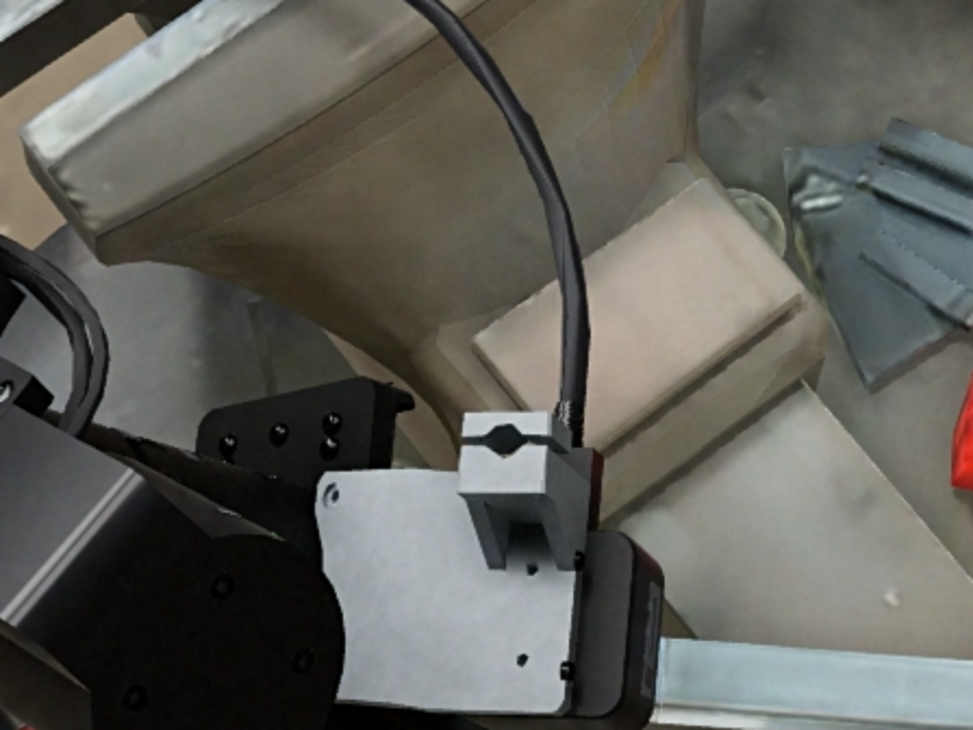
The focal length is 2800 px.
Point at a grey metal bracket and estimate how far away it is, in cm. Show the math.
Pixel: (913, 196)
Edge pixels: (872, 141), (967, 332)
Span in pixels = sqrt((967 - 872)**2 + (332 - 141)**2) = 213 px
Physical span ~ 6.8 cm
Distance from the camera = focal length * physical span / span in pixels = 2800 * 6.8 / 213 = 89.4 cm
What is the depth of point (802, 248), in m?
0.858
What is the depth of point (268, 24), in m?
0.681
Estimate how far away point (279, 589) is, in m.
0.530
